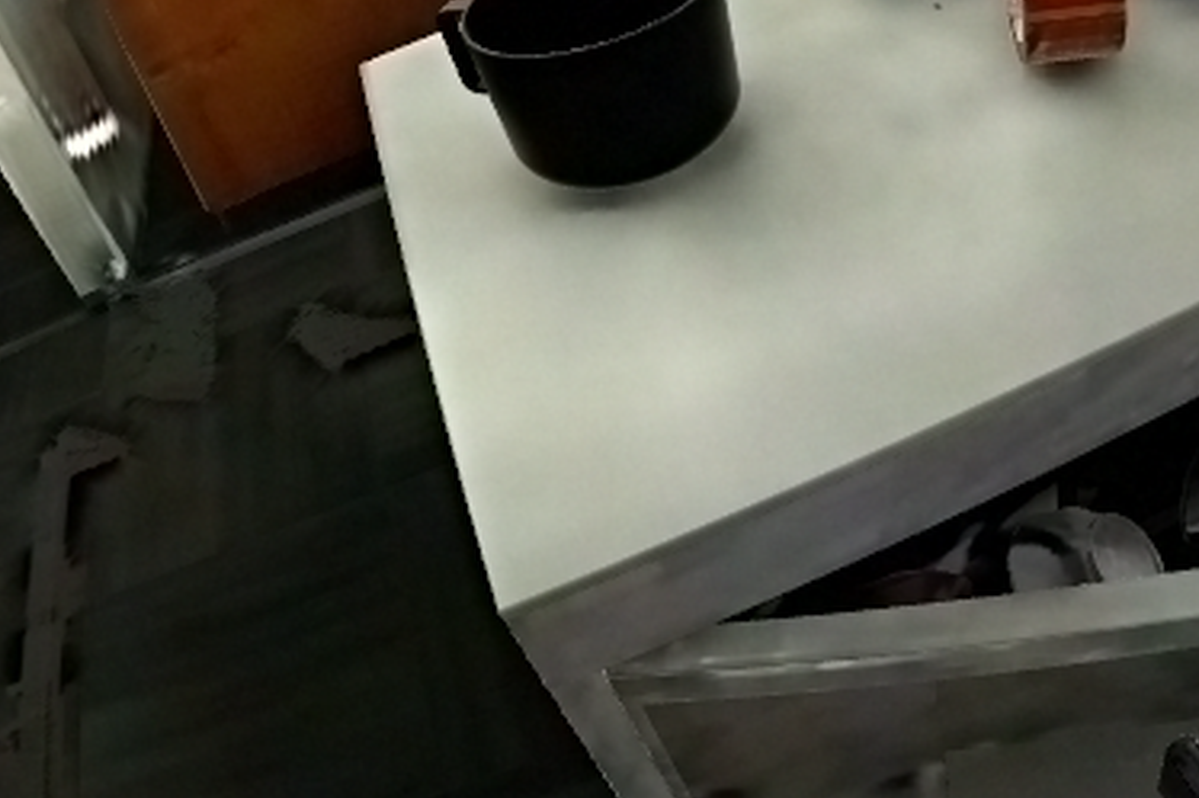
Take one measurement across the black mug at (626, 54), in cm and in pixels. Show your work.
True span ~ 11.6 cm
Endpoints: (494, 107), (727, 14)
Span in the image = sqrt((727 - 494)**2 + (107 - 14)**2) = 251 px
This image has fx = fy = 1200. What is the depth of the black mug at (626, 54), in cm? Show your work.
Distance = focal length * true span / span in the image = 1200 * 11.6 / 251 = 55.5 cm
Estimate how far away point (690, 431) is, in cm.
44.6
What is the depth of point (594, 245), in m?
0.545
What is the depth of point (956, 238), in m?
0.495
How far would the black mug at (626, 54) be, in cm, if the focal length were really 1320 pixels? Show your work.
Distance = focal length * true span / span in the image = 1320 * 11.6 / 251 = 61.0 cm
